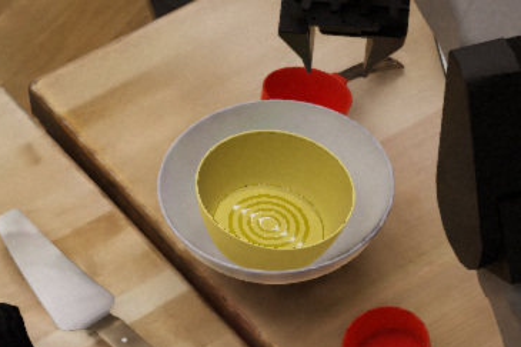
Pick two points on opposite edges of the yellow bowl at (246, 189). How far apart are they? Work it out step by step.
Real span ~ 11.7 cm
Edge pixels: (198, 200), (355, 200)
Span in the image = 355 - 198 = 157 px
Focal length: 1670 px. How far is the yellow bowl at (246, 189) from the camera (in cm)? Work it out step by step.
Depth = focal length * real span / span in the image = 1670 * 11.7 / 157 = 124.5 cm
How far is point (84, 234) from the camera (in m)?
1.326
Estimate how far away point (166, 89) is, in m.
1.422
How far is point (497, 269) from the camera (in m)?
0.886
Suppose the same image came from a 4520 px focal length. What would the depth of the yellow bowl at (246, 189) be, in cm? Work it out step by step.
Depth = focal length * real span / span in the image = 4520 * 11.7 / 157 = 336.8 cm
